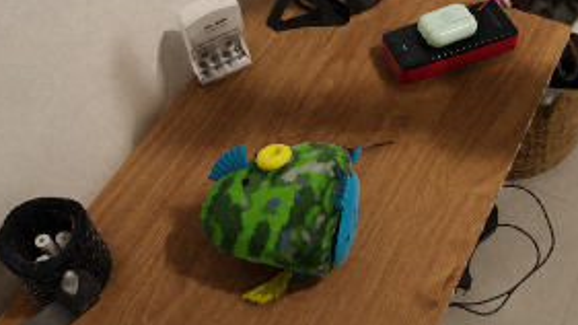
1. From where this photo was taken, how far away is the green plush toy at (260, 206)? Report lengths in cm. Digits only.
63.7
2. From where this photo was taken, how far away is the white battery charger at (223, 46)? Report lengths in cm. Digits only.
85.1
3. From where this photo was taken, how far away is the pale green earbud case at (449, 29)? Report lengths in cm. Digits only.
79.5
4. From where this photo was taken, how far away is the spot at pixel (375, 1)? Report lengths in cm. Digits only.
89.7
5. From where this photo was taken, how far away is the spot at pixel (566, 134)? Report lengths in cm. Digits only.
157.8
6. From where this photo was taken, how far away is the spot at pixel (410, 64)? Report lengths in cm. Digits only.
80.1
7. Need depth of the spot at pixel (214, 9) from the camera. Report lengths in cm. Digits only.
77.4
